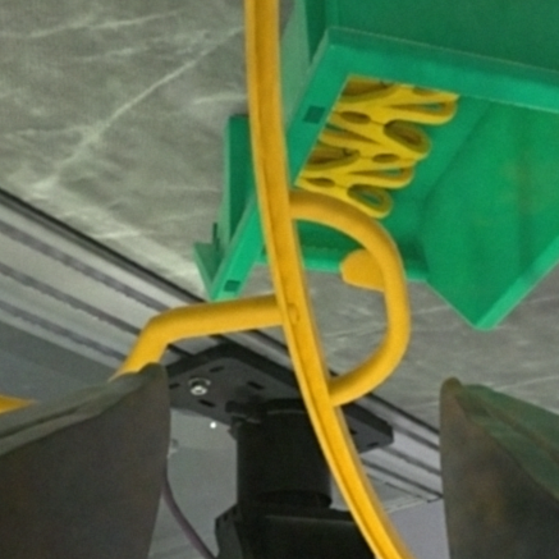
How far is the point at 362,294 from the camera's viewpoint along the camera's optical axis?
20.06 inches

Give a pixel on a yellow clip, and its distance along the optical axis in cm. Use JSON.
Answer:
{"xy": [377, 127], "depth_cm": 35.3}

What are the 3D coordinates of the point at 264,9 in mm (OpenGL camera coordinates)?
(-3, 48, -151)

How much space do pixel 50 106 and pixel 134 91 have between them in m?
0.036

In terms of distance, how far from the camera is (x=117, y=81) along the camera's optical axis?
348mm

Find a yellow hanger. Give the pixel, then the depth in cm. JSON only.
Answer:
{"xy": [260, 310], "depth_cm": 19.4}

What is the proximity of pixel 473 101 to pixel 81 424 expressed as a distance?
30.6 cm

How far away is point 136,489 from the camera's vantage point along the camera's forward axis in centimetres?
10.4

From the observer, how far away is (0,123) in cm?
36.8

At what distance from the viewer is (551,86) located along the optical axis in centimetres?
24.1

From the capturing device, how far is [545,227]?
0.319 meters

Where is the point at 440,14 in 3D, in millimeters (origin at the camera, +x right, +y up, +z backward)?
(50, 82, -259)

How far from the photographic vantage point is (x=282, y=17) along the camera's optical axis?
32.0cm

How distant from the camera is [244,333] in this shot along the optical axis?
0.546 metres
